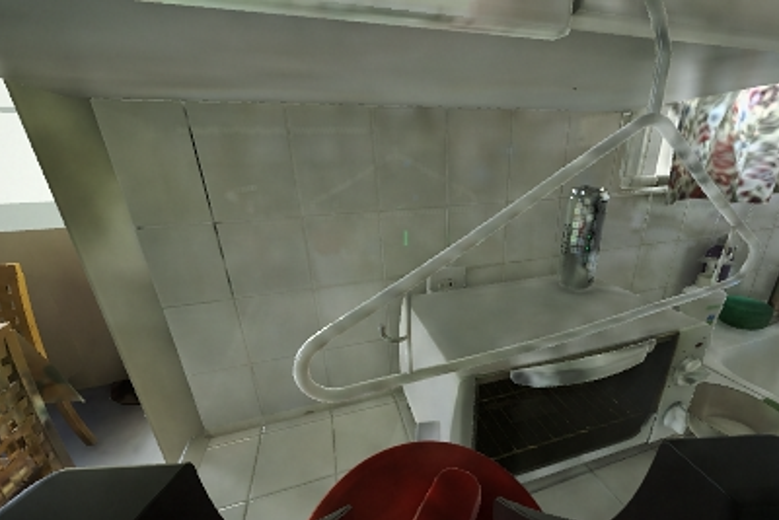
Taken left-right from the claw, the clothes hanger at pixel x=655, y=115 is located 136 millimetres to the right.
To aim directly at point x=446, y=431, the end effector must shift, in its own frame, down.
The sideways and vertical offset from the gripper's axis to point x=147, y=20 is 147 millimetres to the left and 223 millimetres up.
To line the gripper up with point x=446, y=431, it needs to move 32 millimetres to the right.
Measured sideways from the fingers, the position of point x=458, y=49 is 32 millimetres to the right.
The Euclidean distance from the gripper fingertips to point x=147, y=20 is 286 millimetres.
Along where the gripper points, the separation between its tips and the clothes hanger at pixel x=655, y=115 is 86 millimetres.
